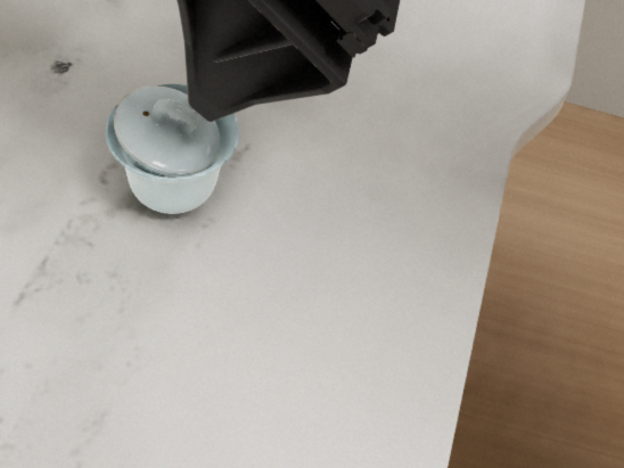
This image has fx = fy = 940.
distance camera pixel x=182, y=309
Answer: 0.413 m.
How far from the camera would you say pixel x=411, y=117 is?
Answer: 0.494 m.
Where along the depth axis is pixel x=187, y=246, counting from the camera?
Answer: 0.433 m.
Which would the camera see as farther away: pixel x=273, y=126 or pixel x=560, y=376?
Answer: Pixel x=560, y=376.
